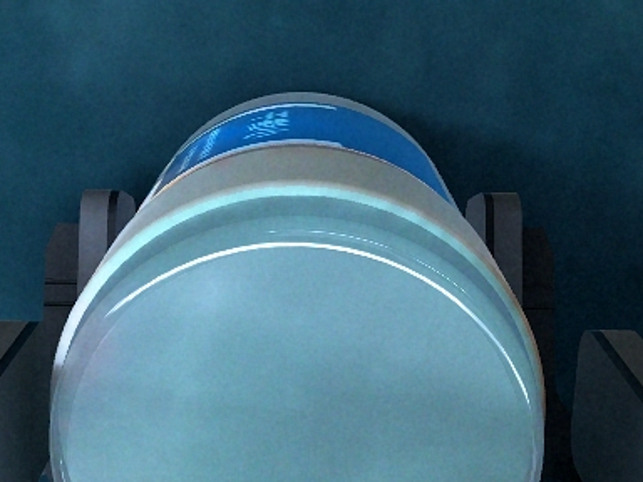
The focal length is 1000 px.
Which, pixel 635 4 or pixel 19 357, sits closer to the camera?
pixel 19 357

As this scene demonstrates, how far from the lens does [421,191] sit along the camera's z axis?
0.14 m

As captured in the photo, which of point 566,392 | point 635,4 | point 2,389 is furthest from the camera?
point 566,392

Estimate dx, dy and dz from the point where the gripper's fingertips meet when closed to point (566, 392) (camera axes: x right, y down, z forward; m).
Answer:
(0.058, 0.014, 0.078)

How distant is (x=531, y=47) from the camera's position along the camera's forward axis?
0.679ft

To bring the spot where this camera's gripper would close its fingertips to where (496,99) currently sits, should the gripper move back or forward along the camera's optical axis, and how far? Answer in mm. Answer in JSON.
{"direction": "forward", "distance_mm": 58}

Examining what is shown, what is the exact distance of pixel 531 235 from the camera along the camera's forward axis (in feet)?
0.61

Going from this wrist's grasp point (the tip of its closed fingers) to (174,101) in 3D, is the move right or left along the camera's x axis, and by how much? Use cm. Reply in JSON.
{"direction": "left", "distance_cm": 3.0}

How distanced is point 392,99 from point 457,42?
0.058 feet

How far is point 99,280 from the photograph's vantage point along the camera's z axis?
0.422ft

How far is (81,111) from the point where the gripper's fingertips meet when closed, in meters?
0.09

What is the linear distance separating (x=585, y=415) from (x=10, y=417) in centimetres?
8.0

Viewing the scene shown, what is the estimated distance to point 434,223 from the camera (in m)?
0.13

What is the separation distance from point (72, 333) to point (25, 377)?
0.036 feet

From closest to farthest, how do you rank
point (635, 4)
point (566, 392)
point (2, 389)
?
point (2, 389), point (635, 4), point (566, 392)

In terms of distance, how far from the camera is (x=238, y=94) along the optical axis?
209 millimetres

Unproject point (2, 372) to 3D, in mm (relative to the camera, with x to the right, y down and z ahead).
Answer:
(-40, 17, 125)

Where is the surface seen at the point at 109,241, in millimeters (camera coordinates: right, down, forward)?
(-38, 0, 180)

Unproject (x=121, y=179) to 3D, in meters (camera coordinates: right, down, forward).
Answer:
(-0.043, -0.013, 0.213)

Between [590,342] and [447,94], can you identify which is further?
[447,94]

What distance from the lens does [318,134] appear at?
159mm

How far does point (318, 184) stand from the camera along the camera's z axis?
0.13 metres

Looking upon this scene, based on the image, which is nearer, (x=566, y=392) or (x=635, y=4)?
(x=635, y=4)

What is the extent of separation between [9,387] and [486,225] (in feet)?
0.30

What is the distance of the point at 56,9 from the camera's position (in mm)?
203
